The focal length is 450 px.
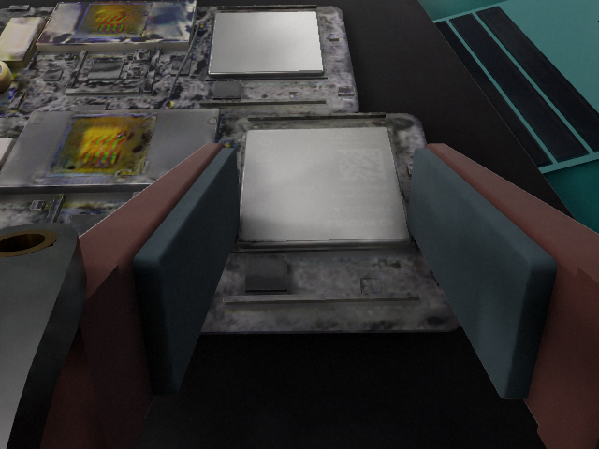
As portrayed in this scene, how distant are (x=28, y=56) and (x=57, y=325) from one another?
6.82 inches

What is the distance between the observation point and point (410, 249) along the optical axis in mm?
108

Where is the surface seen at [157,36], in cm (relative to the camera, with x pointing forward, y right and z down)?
(17.3, -5.4, -7.1)

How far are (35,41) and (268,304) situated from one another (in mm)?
146

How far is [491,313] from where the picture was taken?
0.197 feet

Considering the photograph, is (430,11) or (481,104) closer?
(481,104)

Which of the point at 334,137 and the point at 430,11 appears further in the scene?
the point at 430,11

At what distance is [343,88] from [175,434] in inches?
4.64

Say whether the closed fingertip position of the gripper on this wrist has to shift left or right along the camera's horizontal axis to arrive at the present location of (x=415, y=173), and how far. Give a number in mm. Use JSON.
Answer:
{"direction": "right", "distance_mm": 20}

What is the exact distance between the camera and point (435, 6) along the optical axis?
0.689 ft

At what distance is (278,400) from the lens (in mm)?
103

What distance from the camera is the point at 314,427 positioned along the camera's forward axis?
9.9 centimetres

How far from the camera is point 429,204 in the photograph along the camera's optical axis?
91mm

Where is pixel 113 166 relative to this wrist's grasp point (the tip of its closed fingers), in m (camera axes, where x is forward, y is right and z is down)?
(0.014, -0.056, -0.007)

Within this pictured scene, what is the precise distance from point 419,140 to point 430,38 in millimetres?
71

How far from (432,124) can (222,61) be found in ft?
0.255

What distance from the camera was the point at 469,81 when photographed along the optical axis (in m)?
0.163

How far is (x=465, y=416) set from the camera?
0.320ft

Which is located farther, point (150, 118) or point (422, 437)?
point (150, 118)

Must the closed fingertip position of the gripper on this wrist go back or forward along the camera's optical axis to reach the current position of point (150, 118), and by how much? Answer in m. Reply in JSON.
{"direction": "forward", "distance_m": 0.026}

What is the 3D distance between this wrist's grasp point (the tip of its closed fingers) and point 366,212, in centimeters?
1.3

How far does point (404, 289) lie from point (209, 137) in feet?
0.226

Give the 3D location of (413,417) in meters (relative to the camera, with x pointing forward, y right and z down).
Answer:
(0.098, 0.025, 0.042)

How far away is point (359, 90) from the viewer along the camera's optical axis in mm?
164

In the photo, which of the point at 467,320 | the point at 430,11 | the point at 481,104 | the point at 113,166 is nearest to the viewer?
the point at 467,320

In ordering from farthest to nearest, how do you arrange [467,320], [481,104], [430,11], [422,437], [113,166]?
[430,11]
[481,104]
[113,166]
[422,437]
[467,320]

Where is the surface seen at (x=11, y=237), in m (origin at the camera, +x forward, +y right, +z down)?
(0.042, -0.026, 0.001)
